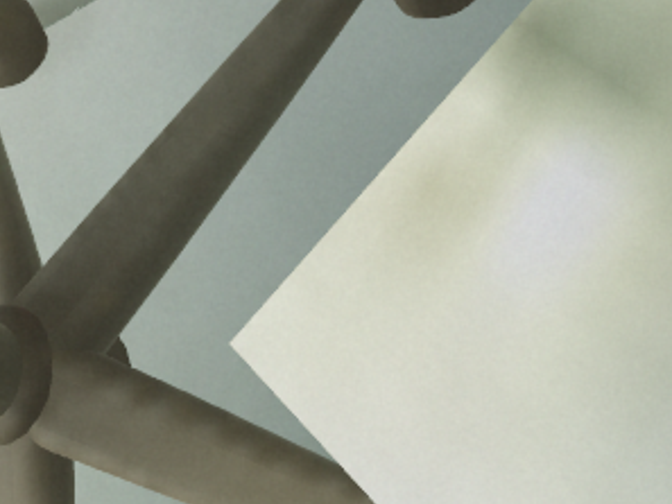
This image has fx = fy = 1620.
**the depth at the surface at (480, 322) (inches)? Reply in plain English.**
About 6.5 in from the camera.

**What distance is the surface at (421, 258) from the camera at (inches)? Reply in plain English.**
I'd estimate 6.7 in.

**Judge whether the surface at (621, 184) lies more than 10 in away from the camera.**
No.

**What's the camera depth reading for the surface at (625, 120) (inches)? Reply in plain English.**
The depth is 6.3 in.

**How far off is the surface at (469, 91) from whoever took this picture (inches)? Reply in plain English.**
The surface at (469, 91) sits about 6.7 in away.

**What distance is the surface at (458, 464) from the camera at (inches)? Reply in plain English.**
It's about 6.5 in away.

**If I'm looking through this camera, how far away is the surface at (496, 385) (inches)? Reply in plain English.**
Around 6.4 in.

